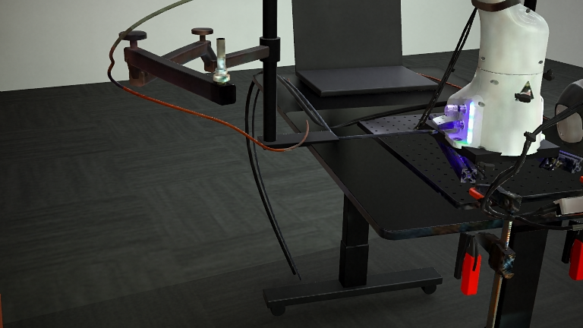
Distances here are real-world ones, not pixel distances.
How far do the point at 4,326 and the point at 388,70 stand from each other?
56.76 inches

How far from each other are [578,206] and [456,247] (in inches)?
69.87

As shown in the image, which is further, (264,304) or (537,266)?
(264,304)

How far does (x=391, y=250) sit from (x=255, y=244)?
1.782 ft

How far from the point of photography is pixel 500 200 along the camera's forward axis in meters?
0.94

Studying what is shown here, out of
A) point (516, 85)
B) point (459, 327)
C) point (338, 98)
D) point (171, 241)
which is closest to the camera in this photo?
point (516, 85)

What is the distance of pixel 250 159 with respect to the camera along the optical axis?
2.01 meters

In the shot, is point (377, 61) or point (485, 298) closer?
point (377, 61)

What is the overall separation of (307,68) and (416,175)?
30.46 inches

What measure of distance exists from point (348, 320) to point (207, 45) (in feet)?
4.07

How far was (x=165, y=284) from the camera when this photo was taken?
2.19 metres

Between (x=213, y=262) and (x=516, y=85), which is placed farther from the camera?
(x=213, y=262)

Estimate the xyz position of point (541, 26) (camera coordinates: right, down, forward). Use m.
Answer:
(0.415, -0.227, 1.019)

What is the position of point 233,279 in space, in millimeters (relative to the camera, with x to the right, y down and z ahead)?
(-211, 417, 2229)

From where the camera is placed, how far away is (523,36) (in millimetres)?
1013

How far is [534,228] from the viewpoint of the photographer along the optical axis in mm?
1051

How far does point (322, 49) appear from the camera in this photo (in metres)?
1.81

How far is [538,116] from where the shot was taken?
42.98 inches

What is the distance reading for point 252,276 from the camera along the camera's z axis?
2.25m

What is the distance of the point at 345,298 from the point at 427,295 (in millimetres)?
290

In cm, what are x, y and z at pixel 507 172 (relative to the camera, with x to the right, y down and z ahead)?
(23.9, 1.0, 67.9)

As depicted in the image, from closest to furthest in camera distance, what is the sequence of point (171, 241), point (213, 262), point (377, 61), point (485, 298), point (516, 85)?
point (516, 85), point (377, 61), point (485, 298), point (213, 262), point (171, 241)

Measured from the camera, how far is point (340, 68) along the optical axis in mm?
1829
